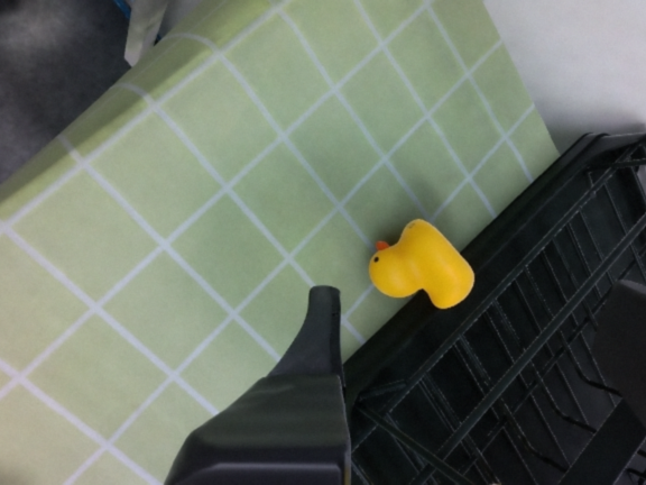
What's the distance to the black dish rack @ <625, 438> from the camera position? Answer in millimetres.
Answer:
152
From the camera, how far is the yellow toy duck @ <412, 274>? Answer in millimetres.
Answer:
230
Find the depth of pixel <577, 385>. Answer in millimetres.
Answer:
321
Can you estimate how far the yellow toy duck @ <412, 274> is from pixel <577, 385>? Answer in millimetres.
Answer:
181
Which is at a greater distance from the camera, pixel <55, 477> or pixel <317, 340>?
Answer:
pixel <55, 477>
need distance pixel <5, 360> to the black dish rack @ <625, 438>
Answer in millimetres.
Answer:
230
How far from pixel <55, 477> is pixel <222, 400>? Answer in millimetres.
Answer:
76
